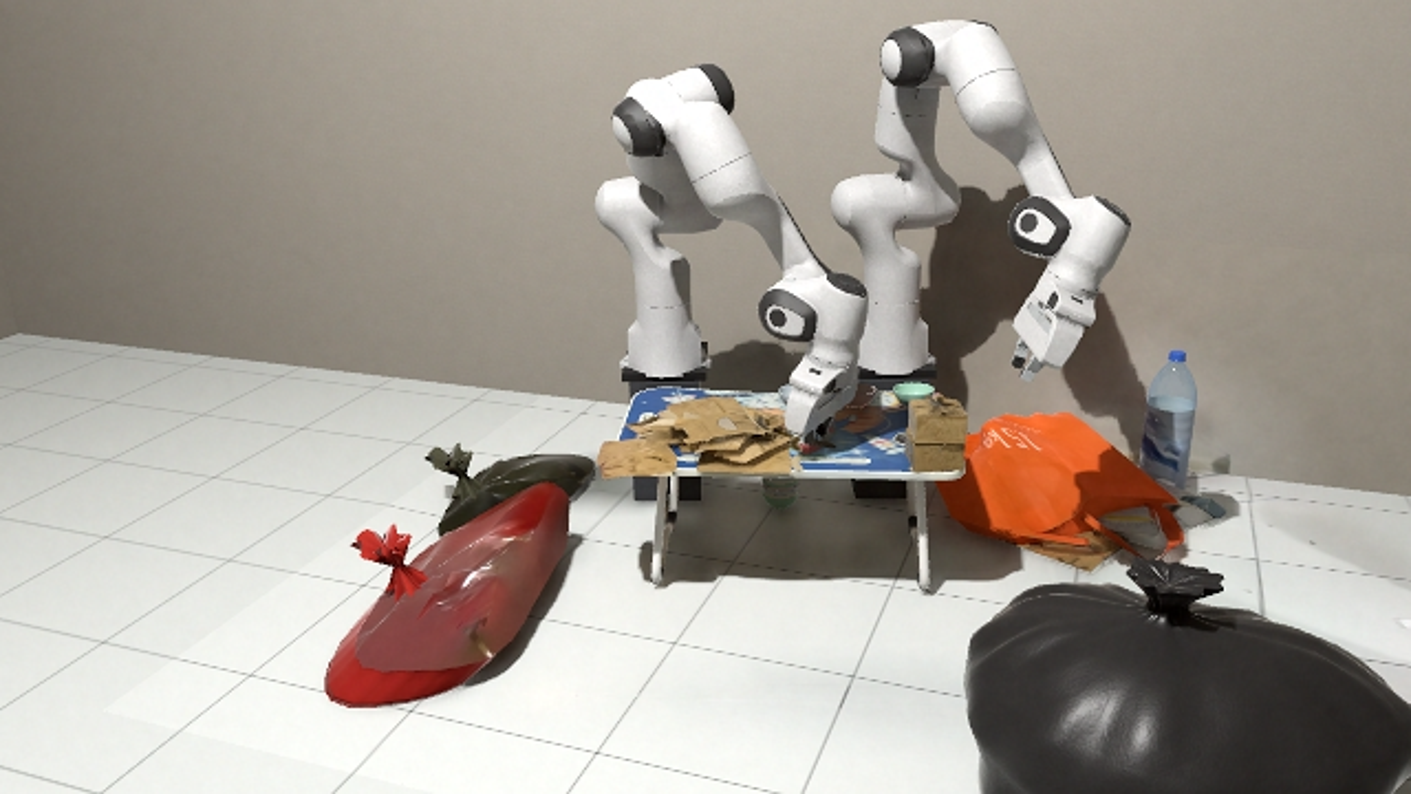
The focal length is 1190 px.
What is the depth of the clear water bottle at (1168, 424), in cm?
241.0
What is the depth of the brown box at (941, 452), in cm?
193.6
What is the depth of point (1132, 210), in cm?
244.4
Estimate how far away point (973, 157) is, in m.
2.519
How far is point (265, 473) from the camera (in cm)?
265.5
